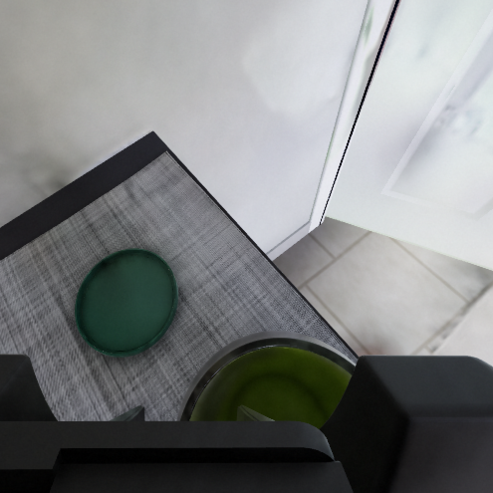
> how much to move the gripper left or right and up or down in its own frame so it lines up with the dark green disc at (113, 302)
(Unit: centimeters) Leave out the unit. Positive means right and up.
[-6.7, -2.8]
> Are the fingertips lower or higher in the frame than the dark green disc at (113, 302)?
lower
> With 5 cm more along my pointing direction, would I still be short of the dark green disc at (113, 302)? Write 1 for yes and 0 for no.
1
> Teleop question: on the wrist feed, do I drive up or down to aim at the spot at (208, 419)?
down
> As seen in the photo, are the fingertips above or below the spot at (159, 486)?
above
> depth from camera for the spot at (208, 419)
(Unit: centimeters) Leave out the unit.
20.0
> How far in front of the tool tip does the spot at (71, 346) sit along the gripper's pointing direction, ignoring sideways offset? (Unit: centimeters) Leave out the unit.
11.0
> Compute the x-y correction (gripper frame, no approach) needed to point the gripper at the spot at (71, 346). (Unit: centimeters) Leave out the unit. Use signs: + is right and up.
[-9.8, -5.6]
